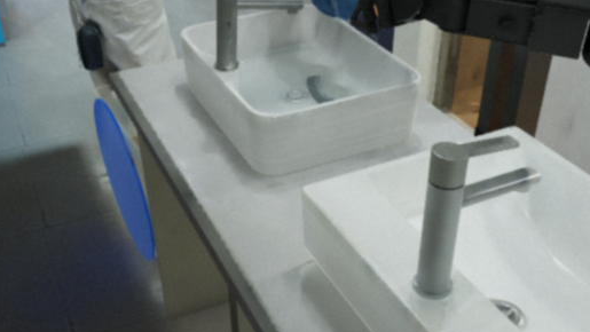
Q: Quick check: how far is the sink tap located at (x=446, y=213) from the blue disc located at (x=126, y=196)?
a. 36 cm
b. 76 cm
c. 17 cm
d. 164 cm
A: d
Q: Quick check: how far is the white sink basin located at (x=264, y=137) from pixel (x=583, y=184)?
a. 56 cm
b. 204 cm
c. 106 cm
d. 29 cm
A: a
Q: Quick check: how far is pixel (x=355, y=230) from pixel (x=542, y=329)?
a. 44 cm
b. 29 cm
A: b
